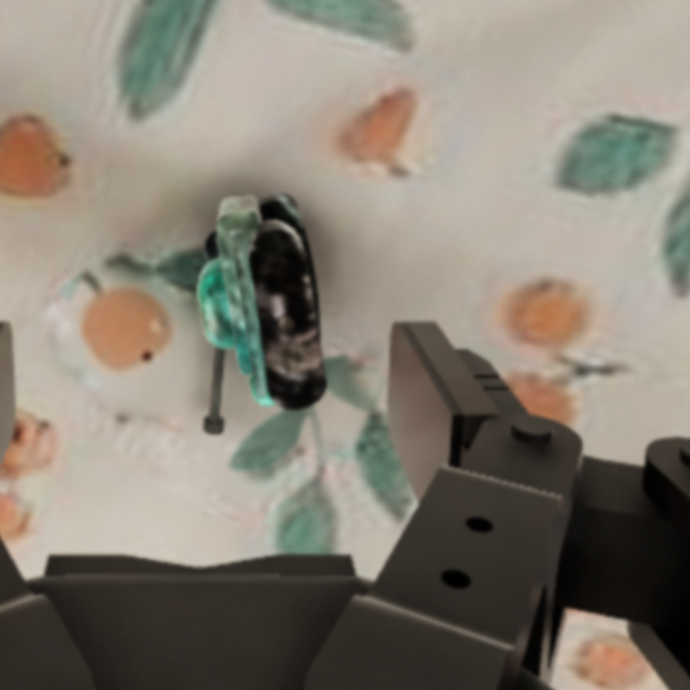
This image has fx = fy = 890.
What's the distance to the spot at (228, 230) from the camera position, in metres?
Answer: The camera is 0.217 m from the spot at (228, 230).
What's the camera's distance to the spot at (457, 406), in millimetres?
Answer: The spot at (457, 406) sits about 128 mm away.
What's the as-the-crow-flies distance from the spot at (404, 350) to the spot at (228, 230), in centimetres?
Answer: Just about 8.1 cm.
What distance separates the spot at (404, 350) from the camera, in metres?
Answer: Roughly 0.151 m.
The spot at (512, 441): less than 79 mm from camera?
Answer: no
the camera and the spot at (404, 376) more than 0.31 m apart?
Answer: no
